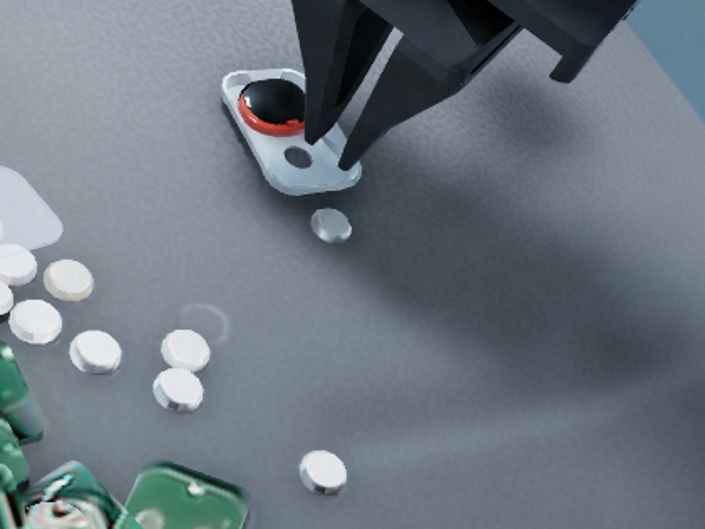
Of the point at (10, 444) and the point at (245, 99), the one in front from the camera's view is the point at (10, 444).
Of the point at (143, 518) and the point at (322, 210), the one in front from the camera's view is the point at (143, 518).
The point at (561, 62) lies at roughly 0.293m from the camera.
From the lens, the point at (449, 69) is about 0.308m away.
The point at (561, 62) lies at a distance from the point at (143, 518) of about 0.154m.
From the lens, the point at (272, 149) is about 0.404m away.
